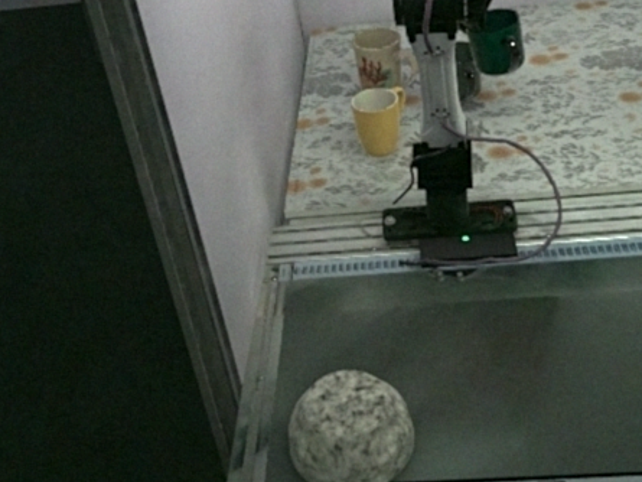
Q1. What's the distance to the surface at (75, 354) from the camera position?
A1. 2.36 metres

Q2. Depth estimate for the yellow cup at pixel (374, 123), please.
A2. 1.46 metres

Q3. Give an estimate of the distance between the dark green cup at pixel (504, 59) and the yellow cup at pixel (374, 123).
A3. 0.24 metres

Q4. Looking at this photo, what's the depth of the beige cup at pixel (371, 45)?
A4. 1.63 metres

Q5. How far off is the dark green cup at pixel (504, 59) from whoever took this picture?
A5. 1.39 metres

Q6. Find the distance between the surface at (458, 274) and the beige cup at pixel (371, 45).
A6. 0.58 metres

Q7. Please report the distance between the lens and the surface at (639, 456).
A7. 1.00 metres

